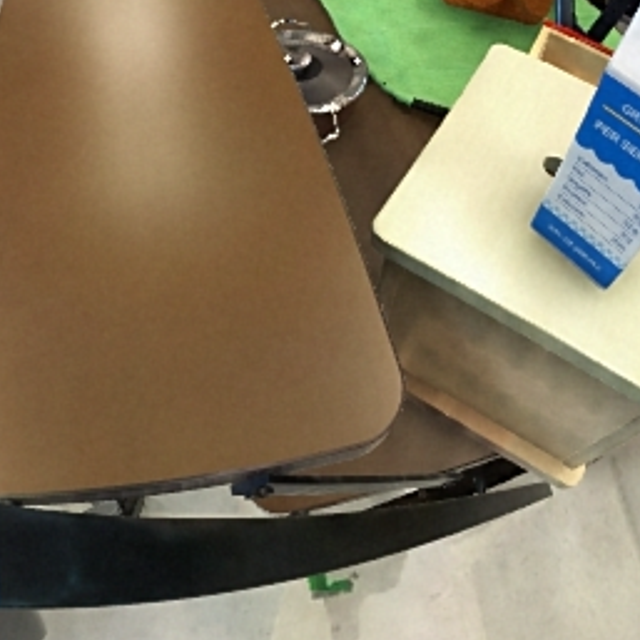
How far would I have to move to get from the blue white milk carton at pixel (x=626, y=148) to the spot at pixel (x=11, y=324) in a straight line? Answer in inches.
7.8
Now determine: the blue white milk carton at pixel (x=626, y=148) or the spot at pixel (x=598, y=444), which is farther from the camera?
spot at pixel (x=598, y=444)
The spot at pixel (x=479, y=138) vs the spot at pixel (x=11, y=324), which is nearer the lens?
spot at pixel (x=11, y=324)
